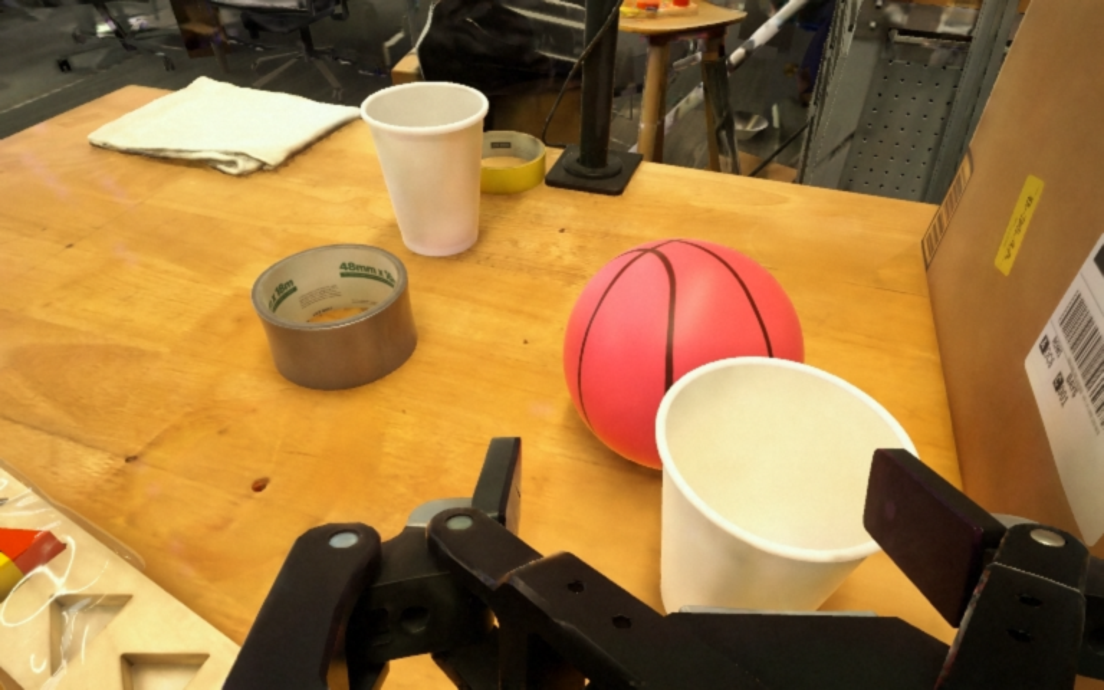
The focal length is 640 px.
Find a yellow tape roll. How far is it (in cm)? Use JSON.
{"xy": [532, 176], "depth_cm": 57.7}
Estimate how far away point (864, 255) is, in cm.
50.8
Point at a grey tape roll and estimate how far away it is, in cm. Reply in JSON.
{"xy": [358, 360], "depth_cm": 37.9}
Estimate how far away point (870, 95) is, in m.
1.054
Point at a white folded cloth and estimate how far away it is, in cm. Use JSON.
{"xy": [256, 122], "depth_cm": 64.8}
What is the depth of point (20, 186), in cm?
58.2
